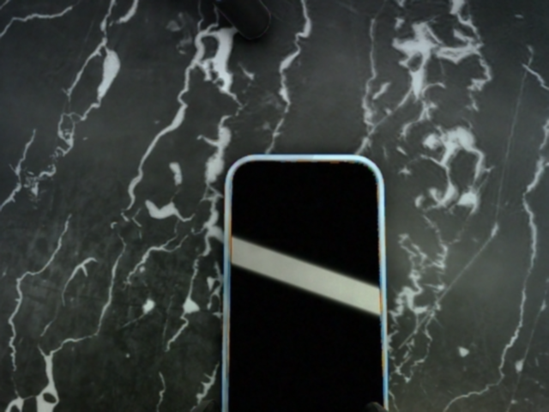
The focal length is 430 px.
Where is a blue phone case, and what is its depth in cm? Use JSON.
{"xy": [244, 159], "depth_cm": 20.5}
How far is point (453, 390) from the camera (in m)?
0.207
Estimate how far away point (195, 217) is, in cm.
21.8
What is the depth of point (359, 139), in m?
0.218
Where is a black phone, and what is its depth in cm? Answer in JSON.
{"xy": [277, 328], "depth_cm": 19.4}
